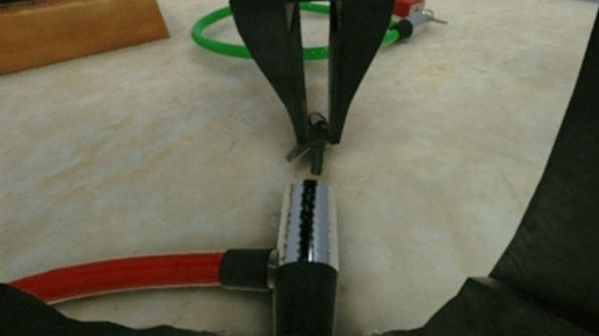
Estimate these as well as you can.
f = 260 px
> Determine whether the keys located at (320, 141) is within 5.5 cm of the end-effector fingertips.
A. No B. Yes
A
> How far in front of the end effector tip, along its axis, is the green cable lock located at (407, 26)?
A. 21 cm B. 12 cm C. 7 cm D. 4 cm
A
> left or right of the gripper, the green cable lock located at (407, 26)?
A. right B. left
A
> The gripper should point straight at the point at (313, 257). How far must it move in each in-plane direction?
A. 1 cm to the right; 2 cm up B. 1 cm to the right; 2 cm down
A
